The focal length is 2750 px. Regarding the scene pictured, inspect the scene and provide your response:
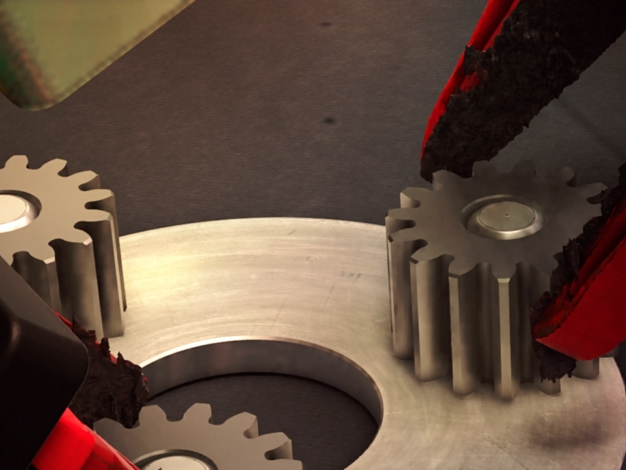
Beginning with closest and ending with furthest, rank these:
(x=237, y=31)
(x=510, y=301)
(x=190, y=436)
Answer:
1. (x=190, y=436)
2. (x=510, y=301)
3. (x=237, y=31)

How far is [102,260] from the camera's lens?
1.641 ft

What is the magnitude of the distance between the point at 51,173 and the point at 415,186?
0.089 m

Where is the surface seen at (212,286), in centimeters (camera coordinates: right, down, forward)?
(-1.9, 1.0, 52.3)

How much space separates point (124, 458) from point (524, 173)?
0.150 metres

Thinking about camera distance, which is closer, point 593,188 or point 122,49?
point 122,49

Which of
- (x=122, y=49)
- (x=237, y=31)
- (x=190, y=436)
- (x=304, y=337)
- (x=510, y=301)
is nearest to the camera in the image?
(x=122, y=49)

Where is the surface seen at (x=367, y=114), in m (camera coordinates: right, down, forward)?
(0.012, -0.026, 0.595)

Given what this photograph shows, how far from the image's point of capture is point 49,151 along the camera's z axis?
59.0 centimetres

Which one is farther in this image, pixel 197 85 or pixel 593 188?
pixel 197 85

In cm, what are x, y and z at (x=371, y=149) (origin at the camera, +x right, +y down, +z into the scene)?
(1.2, -1.8, 58.2)

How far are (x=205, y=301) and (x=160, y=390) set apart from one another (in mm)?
22

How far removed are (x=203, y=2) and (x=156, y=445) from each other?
231 mm

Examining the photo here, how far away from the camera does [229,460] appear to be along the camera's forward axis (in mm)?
430

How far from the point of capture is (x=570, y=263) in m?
0.452

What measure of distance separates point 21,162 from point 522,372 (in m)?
0.104

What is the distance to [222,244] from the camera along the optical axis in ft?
1.757

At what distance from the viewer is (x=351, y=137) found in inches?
23.12

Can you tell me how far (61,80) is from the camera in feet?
1.182

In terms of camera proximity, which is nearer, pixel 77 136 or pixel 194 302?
pixel 194 302

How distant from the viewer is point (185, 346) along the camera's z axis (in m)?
0.505

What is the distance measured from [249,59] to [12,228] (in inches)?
5.38

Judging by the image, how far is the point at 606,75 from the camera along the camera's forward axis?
60.4 cm
